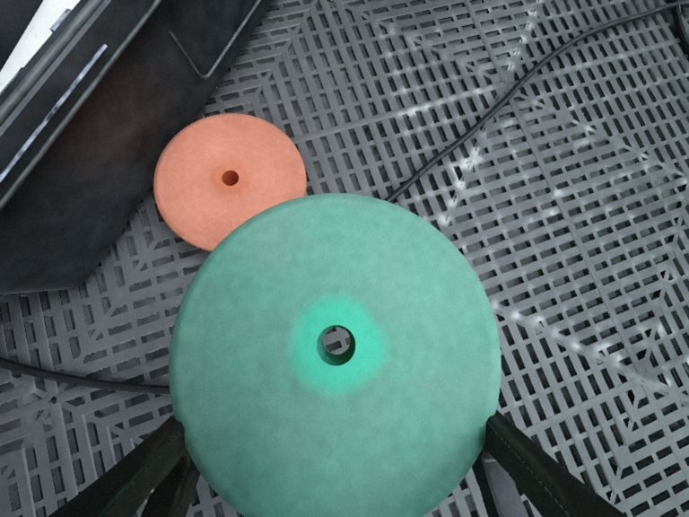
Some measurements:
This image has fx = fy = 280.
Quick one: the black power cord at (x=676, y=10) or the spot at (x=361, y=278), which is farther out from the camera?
the black power cord at (x=676, y=10)

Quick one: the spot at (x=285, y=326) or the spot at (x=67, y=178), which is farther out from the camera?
the spot at (x=67, y=178)

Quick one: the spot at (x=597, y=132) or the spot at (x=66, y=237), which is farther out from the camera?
the spot at (x=597, y=132)

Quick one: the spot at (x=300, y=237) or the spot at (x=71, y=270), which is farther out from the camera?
the spot at (x=71, y=270)

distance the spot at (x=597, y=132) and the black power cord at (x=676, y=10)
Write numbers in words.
one hundred seventy-eight millimetres

